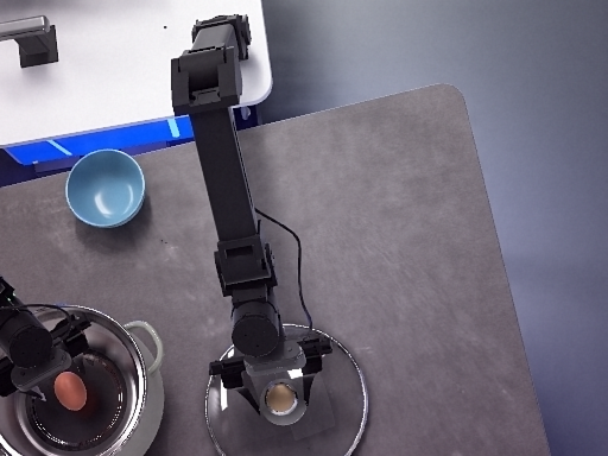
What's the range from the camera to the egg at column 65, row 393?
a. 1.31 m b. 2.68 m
b

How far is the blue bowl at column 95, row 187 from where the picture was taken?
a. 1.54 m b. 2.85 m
b

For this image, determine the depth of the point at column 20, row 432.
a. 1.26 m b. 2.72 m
b

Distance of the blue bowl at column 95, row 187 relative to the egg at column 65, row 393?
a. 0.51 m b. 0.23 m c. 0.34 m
c

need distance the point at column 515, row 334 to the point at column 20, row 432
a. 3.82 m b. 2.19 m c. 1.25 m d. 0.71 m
d

